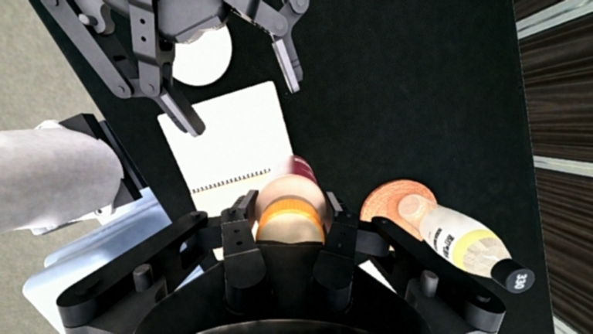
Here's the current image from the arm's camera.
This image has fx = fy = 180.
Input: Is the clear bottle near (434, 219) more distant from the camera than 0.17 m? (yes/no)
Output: yes
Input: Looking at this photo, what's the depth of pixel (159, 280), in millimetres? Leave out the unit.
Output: 69
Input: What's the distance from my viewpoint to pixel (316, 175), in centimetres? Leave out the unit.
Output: 36
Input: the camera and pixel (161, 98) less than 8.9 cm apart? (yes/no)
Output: no
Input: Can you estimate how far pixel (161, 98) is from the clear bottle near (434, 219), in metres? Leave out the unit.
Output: 0.36
